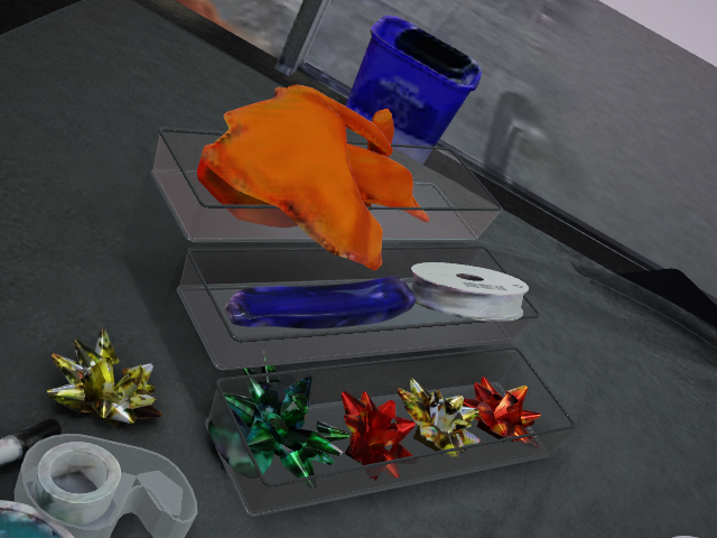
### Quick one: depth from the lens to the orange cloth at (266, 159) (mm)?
Close to 579 mm.

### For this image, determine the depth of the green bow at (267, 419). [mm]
The depth is 544 mm.

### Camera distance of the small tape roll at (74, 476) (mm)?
491 mm, roughly.

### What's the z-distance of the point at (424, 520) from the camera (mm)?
Estimated at 575 mm.

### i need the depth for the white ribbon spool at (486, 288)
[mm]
It's roughly 641 mm from the lens.

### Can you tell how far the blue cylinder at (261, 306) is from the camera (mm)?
That's 581 mm.

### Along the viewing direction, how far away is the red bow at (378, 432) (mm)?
It's about 590 mm away.

